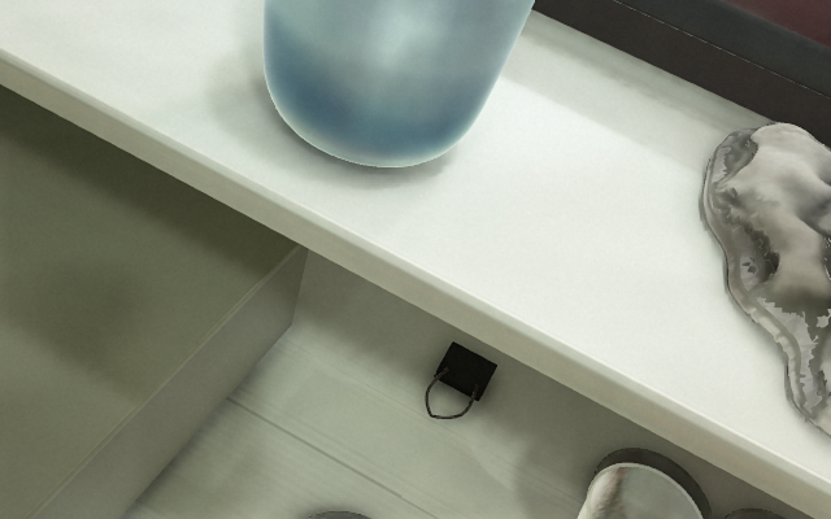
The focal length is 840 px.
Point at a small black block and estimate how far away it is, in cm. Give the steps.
Position in the image: (462, 361)
Endpoints: (434, 375), (480, 399)
Apparent span = √((480 − 434)² + (399 − 375)²) = 52 px
Physical span ≈ 3.8 cm
Depth = focal length × physical span / apparent span = 840 × 3.8 / 52 = 61.4 cm
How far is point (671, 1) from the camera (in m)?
0.388
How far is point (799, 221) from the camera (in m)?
0.325
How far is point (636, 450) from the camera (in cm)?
60.6
